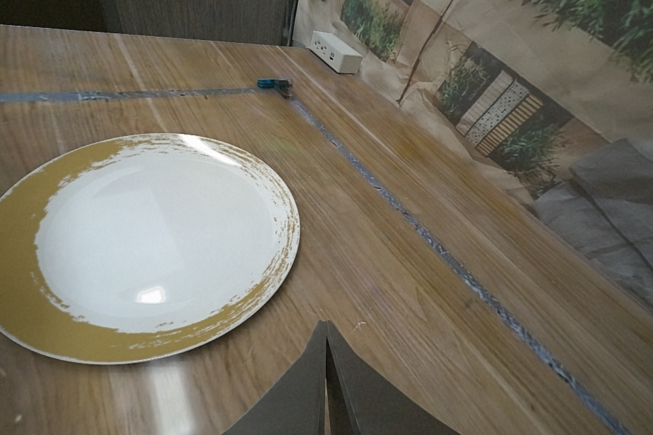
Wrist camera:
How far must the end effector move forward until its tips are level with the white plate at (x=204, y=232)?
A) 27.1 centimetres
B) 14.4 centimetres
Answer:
B
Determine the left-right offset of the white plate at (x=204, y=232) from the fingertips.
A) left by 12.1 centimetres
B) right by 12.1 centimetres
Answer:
A
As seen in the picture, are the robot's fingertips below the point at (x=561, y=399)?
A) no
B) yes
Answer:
A
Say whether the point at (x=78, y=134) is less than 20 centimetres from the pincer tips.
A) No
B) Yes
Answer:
A
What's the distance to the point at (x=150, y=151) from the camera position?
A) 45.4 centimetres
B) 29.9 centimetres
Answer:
B
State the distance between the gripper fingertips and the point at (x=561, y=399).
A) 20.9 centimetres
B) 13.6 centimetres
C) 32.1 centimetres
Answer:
C
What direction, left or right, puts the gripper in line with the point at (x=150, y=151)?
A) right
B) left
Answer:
B
